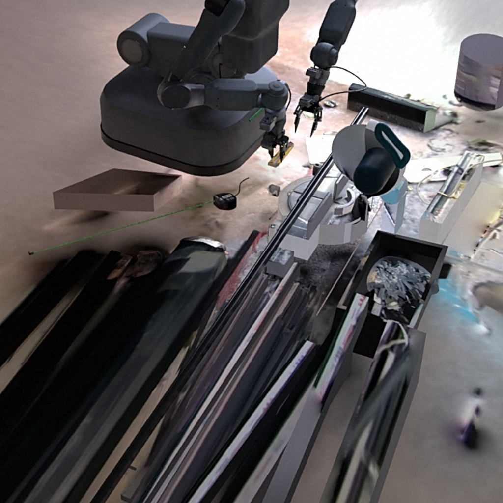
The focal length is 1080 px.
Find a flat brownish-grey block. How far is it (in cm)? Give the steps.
Pixel: (129, 195)
Endpoints: (62, 188), (182, 191)
Span in the image = sqrt((182 - 62)**2 + (191 - 188)**2) = 120 px
Real span ~ 43.7 cm
Distance = focal length * real span / span in the image = 1080 * 43.7 / 120 = 393.3 cm
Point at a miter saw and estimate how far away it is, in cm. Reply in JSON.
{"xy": [329, 213], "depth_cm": 375.6}
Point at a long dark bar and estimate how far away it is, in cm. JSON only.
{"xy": [223, 378], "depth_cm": 315.5}
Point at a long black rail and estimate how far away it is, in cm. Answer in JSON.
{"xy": [229, 311], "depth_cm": 333.1}
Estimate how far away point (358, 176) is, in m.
3.47
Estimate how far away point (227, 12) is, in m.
3.56
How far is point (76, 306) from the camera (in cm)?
346.7
